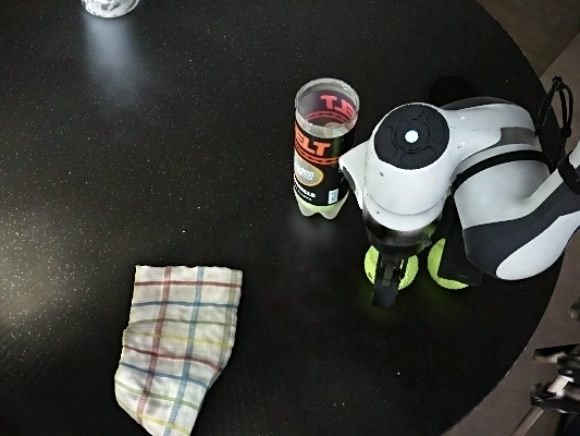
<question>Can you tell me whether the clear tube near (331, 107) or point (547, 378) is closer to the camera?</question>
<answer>The clear tube near (331, 107).</answer>
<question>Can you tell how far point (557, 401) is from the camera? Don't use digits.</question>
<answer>One hundred nineteen centimetres.</answer>
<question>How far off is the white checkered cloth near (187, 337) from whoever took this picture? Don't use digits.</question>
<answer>One hundred thirteen centimetres.</answer>
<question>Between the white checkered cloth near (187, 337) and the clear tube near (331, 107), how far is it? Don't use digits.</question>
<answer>Thirty-four centimetres.</answer>
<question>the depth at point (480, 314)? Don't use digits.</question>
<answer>One hundred eighteen centimetres.</answer>
